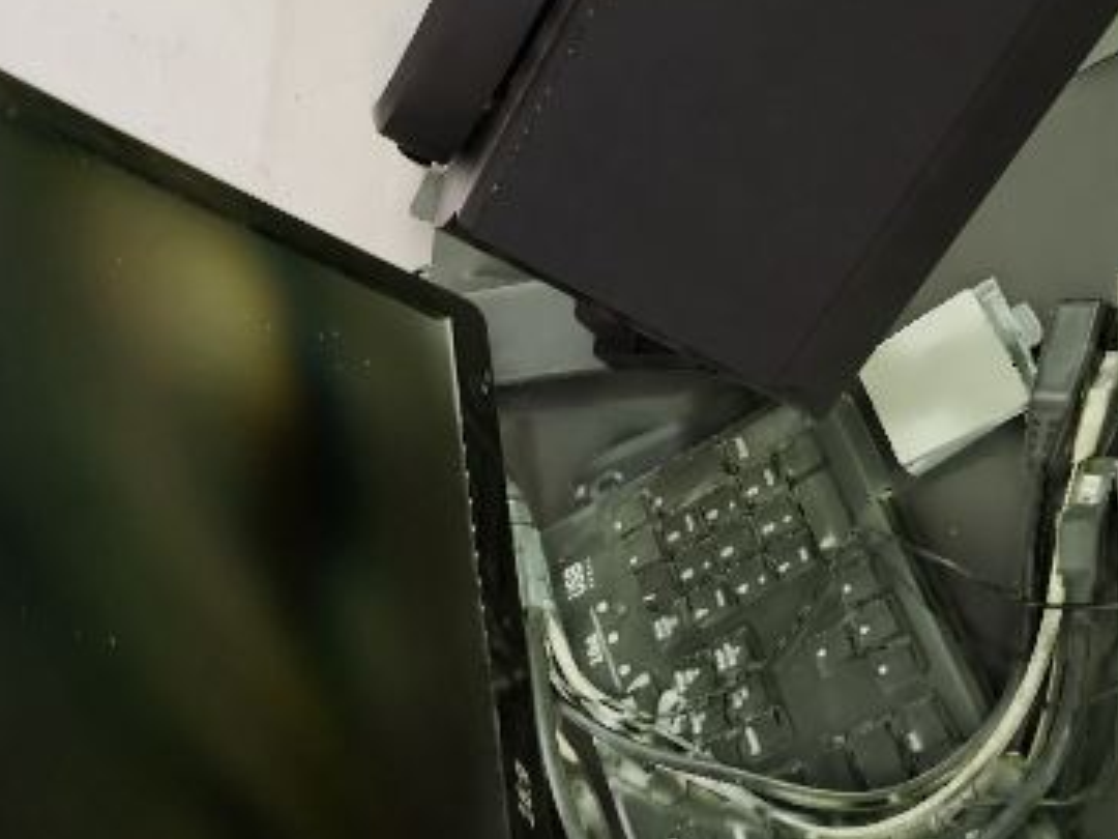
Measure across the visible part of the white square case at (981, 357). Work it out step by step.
True span ≈ 7.1 cm
Endpoints: (882, 419), (1040, 321)
Span in the image = √((1040 - 882)² + (419 - 321)²) = 186 px
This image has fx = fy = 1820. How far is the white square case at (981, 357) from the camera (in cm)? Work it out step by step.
Distance from the camera = focal length × true span / span in the image = 1820 × 7.1 / 186 = 69.5 cm
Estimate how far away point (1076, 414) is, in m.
0.676
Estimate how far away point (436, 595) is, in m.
0.732
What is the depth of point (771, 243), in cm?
31.5
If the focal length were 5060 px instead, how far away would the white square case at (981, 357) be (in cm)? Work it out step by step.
Distance from the camera = focal length × true span / span in the image = 5060 × 7.1 / 186 = 193.2 cm
